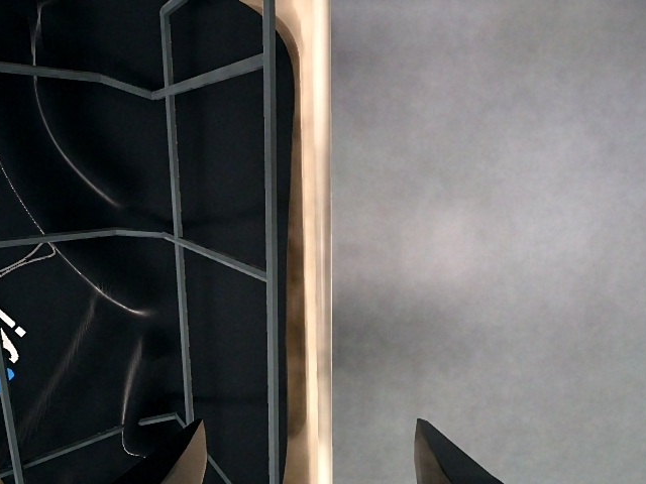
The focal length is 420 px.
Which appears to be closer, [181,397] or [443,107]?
[181,397]

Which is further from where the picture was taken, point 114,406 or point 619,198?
point 619,198

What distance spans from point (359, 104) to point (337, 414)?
24.8cm

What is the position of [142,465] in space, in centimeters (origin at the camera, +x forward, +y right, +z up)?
(6.4, -2.7, -3.4)

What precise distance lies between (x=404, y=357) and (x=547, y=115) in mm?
207

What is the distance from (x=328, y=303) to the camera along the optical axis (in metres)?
0.076

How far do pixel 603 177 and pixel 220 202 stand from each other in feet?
0.892

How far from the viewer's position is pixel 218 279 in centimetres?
21.1

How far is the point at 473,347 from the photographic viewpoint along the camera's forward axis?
33.9cm

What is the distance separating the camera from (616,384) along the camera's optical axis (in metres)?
0.347

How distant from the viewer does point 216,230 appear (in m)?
0.204

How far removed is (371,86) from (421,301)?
0.164m

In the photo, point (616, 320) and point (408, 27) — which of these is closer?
point (408, 27)

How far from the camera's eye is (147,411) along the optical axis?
0.227 m

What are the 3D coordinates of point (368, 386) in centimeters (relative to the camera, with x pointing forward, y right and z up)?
(34.7, 3.8, -11.9)

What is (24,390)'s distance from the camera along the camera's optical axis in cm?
24.2

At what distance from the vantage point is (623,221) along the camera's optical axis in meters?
0.313
